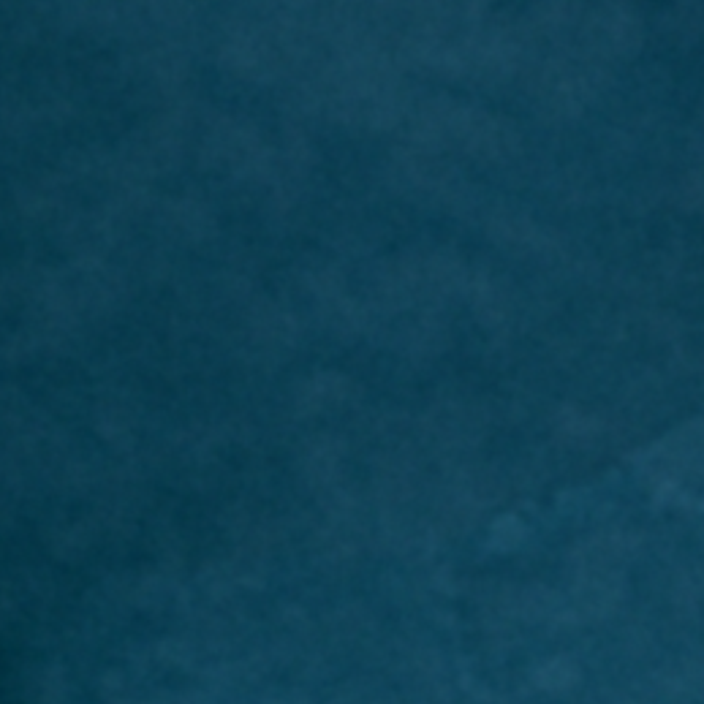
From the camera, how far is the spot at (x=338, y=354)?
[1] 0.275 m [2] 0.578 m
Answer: 1
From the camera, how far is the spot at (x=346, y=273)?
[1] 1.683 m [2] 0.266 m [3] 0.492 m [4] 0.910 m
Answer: 2
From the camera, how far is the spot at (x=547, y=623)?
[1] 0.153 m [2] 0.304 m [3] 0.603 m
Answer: 2
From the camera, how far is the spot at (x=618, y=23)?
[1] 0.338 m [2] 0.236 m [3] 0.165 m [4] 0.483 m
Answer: 2
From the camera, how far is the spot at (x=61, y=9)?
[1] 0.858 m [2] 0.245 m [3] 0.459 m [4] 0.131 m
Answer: 2
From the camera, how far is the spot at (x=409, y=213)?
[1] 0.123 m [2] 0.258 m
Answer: 2
